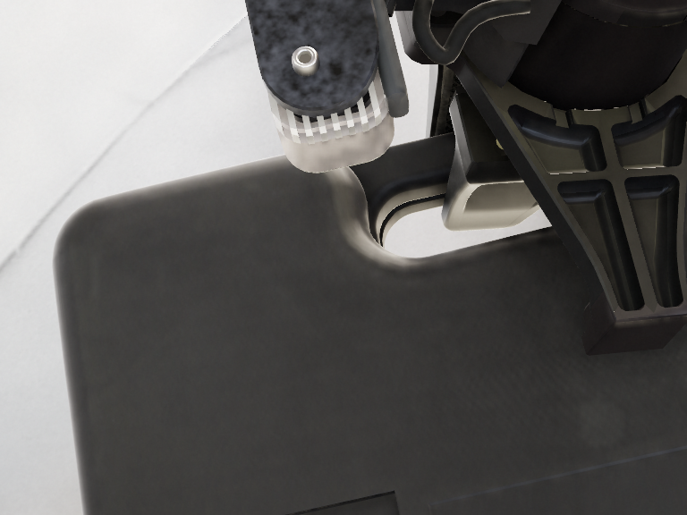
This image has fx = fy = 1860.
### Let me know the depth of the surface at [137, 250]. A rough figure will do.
49 cm

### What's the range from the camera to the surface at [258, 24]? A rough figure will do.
38 cm

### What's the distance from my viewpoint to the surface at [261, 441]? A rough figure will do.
46 cm

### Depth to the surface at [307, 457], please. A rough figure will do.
46 cm

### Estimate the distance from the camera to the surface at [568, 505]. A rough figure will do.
44 cm

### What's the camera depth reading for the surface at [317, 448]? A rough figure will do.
46 cm

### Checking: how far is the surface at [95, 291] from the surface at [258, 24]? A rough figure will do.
13 cm

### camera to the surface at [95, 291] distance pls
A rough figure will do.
49 cm

